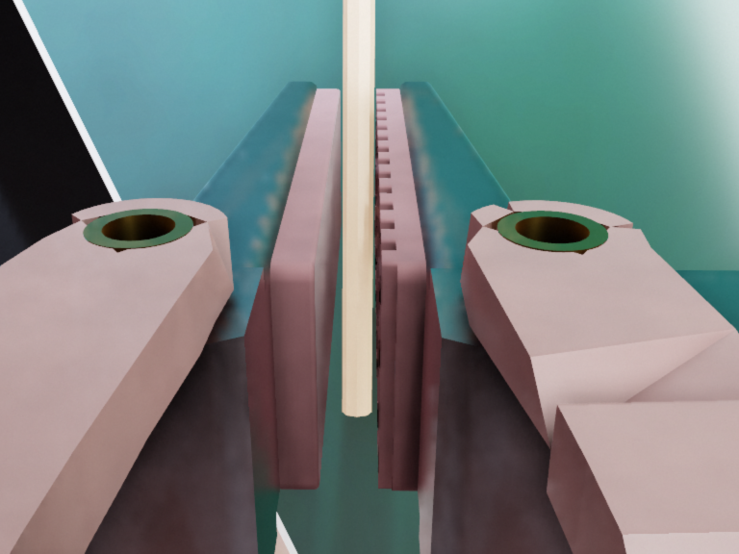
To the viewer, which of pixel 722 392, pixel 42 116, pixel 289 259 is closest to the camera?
pixel 722 392

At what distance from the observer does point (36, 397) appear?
0.099 ft

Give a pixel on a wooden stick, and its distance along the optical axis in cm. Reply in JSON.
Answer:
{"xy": [359, 170], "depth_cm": 10.9}

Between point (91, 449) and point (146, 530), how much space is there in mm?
22

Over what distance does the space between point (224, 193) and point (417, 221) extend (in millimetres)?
16

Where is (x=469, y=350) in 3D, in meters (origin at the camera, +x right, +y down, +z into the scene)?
(0.005, 0.004, 0.043)

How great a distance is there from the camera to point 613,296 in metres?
0.04

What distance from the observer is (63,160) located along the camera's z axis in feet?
1.95

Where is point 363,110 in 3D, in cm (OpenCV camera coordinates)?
(-0.1, -2.2, 10.8)

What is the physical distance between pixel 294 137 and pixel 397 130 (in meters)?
0.01

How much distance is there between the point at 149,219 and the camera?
0.05 meters

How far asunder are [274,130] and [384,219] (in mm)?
25

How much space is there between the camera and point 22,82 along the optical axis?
58.4cm

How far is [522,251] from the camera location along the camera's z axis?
0.141 feet

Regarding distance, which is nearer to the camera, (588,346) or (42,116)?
(588,346)

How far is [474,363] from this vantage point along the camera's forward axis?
44 mm

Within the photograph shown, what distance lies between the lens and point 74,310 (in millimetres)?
36

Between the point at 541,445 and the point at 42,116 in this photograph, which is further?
the point at 42,116
